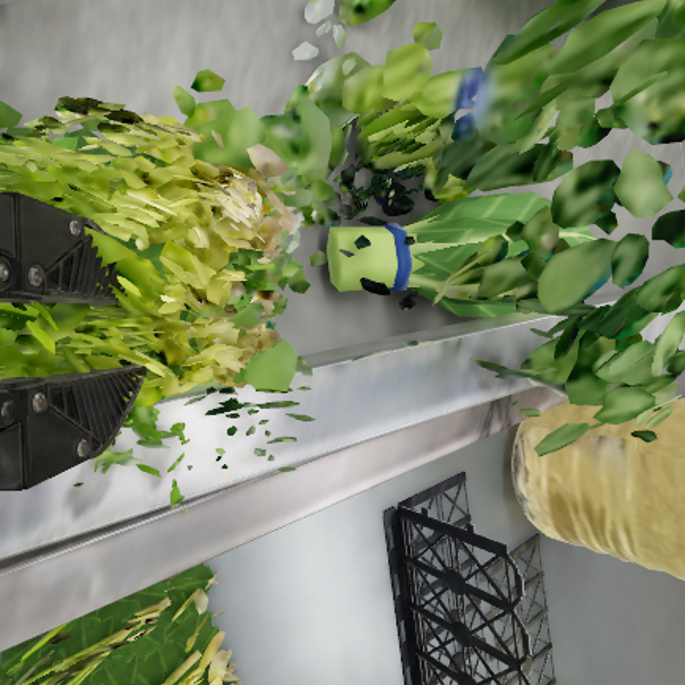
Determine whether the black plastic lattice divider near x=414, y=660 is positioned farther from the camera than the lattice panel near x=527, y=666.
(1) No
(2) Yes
(1)
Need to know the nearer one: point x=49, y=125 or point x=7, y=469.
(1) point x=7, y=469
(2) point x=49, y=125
(1)
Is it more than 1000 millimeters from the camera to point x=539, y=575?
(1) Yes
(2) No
(2)
